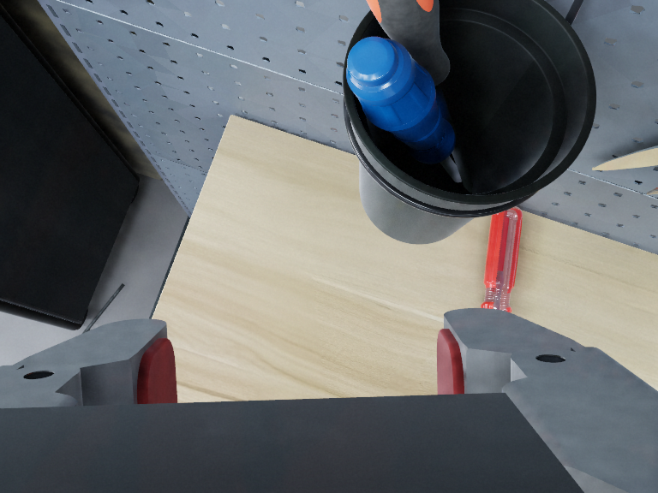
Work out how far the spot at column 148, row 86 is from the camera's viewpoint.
54.5cm

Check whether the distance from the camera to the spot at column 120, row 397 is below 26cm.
yes

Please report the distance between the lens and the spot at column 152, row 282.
114.0cm

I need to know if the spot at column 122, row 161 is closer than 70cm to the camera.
no

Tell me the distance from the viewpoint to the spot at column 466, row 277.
50.6cm

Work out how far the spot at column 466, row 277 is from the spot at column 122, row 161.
68.7cm

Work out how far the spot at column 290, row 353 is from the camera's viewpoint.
49.1cm

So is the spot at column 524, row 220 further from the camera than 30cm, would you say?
yes

